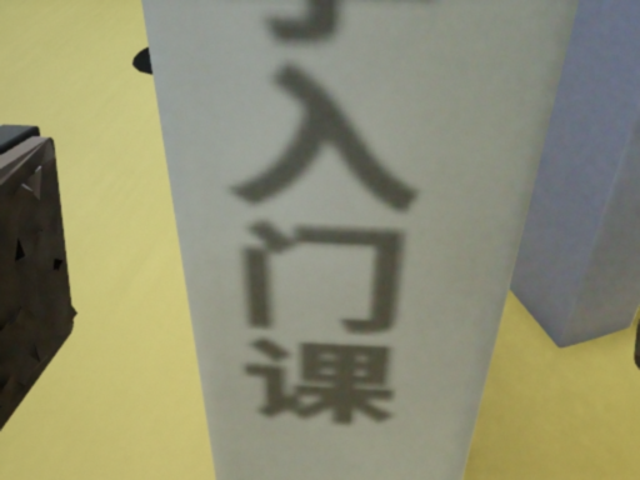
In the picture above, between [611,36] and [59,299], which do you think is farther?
[611,36]

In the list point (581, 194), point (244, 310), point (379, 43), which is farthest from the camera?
point (581, 194)

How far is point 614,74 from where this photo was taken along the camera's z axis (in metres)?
0.209

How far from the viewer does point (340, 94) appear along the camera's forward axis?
61 millimetres

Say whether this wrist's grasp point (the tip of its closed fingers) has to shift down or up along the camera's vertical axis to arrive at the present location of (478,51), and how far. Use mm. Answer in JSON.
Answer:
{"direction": "up", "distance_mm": 17}

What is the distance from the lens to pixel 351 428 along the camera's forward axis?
9.2 cm

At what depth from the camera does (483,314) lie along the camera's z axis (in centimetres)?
7.8

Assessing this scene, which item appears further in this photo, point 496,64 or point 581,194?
point 581,194

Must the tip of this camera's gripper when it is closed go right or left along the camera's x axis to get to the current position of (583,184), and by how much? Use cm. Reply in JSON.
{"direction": "right", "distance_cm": 8.2}

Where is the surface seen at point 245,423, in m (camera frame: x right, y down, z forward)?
(-0.010, 0.024, 0.092)

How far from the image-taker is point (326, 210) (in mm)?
70

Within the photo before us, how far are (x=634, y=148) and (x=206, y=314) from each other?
173 millimetres

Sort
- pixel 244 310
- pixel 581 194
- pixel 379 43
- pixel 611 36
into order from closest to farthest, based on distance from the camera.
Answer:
pixel 379 43 → pixel 244 310 → pixel 611 36 → pixel 581 194

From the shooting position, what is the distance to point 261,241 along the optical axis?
7.3 centimetres

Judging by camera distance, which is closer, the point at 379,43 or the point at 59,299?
the point at 379,43

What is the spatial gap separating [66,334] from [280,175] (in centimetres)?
3.7

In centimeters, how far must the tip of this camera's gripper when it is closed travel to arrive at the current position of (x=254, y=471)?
3.7

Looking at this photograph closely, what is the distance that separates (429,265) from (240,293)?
0.067ft

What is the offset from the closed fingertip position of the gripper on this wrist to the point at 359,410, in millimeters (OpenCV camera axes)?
(1, 20, 6)

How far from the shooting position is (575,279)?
0.248 metres

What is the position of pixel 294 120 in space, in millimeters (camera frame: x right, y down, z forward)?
(-2, -11, 63)

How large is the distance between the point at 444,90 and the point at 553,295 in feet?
0.718

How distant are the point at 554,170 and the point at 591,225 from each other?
0.96 inches

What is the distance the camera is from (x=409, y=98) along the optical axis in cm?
6.1

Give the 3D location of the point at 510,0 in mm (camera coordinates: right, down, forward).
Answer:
(15, -19, 56)

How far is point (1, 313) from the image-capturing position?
69mm
